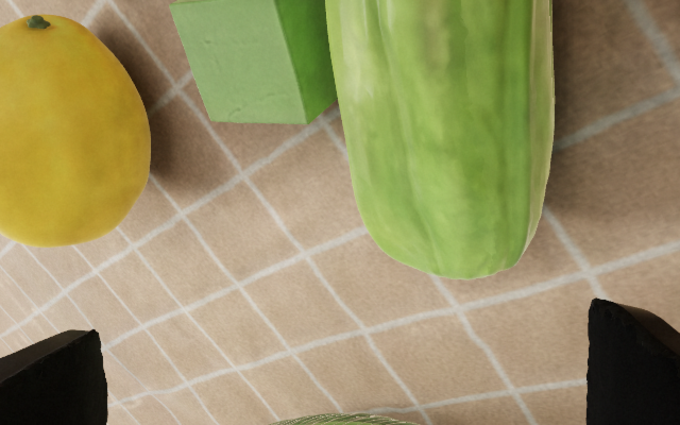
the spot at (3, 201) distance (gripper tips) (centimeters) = 16.0
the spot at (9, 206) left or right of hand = left
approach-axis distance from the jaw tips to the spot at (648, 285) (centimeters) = 7.9
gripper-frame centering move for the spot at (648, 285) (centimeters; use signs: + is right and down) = [8.4, 1.0]
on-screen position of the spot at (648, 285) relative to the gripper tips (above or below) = above
